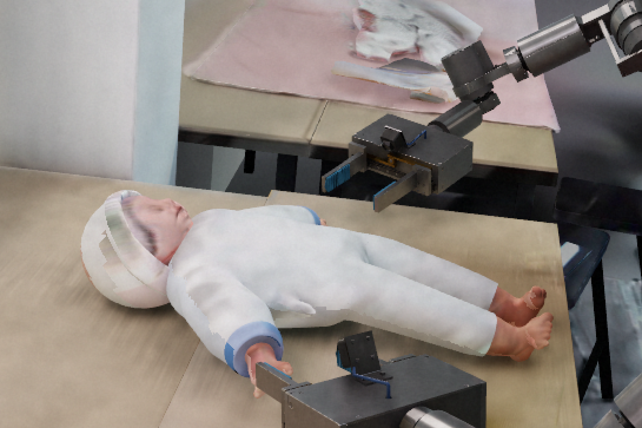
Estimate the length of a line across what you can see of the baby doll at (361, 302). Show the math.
Actual size ≈ 49.1 cm
Edges: (88, 277), (552, 321)
Size in the image = √((552 − 88)² + (321 − 277)²) = 466 px
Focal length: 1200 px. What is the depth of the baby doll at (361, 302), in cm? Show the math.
Distance from the camera = focal length × actual size / size in the image = 1200 × 49.1 / 466 = 126.4 cm
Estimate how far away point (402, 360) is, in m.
1.038
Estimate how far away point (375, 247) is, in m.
1.333
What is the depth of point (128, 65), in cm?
158.2
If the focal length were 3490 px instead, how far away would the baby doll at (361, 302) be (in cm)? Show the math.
Distance from the camera = focal length × actual size / size in the image = 3490 × 49.1 / 466 = 367.7 cm
